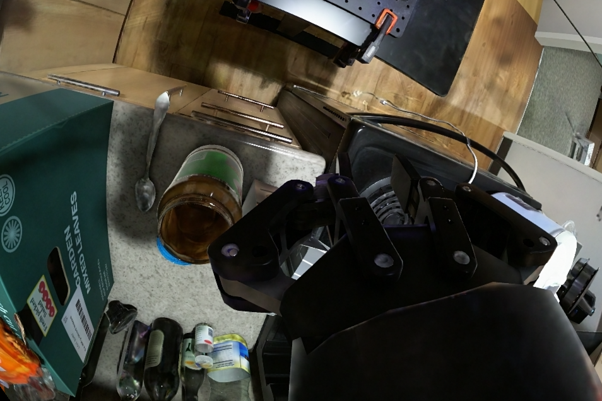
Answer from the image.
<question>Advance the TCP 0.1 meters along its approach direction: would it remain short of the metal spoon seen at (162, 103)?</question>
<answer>yes</answer>
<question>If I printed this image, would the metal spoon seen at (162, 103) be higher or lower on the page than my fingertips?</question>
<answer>higher</answer>
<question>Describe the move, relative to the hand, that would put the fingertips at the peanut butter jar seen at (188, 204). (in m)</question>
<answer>left: 0.220 meters, down: 0.119 meters and forward: 0.132 meters</answer>
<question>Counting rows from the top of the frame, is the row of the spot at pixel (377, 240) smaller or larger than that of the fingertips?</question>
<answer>larger</answer>
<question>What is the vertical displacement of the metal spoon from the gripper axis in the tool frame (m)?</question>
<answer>up: 0.012 meters</answer>
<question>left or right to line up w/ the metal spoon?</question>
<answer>left</answer>
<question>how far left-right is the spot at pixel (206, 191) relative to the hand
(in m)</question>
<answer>left: 0.157 meters</answer>
